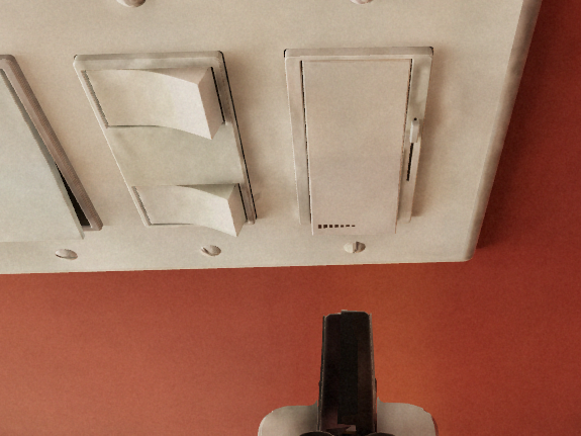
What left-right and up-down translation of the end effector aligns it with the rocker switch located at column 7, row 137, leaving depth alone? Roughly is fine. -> Pointing the fingers straight at the rocker switch located at column 7, row 137 calls for a shift of 8 centimeters left and 5 centimeters up.
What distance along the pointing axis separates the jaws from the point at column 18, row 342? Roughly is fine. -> Counting only the direction the gripper points, the point at column 18, row 342 is ahead of the jaw tips by 8 centimeters.
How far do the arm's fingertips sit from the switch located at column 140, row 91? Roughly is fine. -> The switch located at column 140, row 91 lies roughly 8 centimeters from the fingertips.
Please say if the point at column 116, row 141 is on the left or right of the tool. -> In this image, the point at column 116, row 141 sits on the gripper's left.
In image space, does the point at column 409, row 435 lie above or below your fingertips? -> The point at column 409, row 435 appears below the fingertips in the shot.
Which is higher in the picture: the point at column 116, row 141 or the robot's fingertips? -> In the picture, the point at column 116, row 141 appears higher than the robot's fingertips.
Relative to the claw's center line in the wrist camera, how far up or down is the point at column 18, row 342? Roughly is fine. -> In the gripper frame, the vertical correction needed to align with the point at column 18, row 342 is 7 centimeters down.
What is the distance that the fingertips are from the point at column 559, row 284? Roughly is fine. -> The gap between the jaw tips and the point at column 559, row 284 is about 11 centimeters.
